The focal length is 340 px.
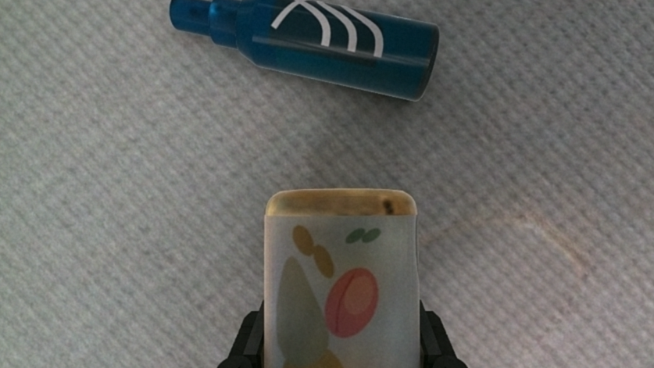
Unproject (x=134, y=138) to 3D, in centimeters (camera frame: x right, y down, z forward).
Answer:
(-12.2, -2.8, 22.5)

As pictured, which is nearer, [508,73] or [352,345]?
[352,345]

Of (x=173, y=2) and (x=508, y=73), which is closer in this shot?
(x=173, y=2)

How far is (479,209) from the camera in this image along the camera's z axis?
0.699 feet

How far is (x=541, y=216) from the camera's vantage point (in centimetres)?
21.1

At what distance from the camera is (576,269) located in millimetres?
208

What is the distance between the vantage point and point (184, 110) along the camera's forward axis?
0.738 ft

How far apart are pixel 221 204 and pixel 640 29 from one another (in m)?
0.289

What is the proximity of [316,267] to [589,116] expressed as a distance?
0.681 feet

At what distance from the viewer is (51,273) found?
223mm

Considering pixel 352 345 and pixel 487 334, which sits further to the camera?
pixel 487 334

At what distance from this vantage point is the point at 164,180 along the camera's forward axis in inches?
8.79

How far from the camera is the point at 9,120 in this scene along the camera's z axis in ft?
0.753

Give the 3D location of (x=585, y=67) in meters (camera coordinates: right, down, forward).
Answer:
(0.165, -0.074, 0.215)

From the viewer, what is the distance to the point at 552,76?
215 mm

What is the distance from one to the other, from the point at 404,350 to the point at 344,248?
0.042 metres

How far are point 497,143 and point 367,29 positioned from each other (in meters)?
0.108
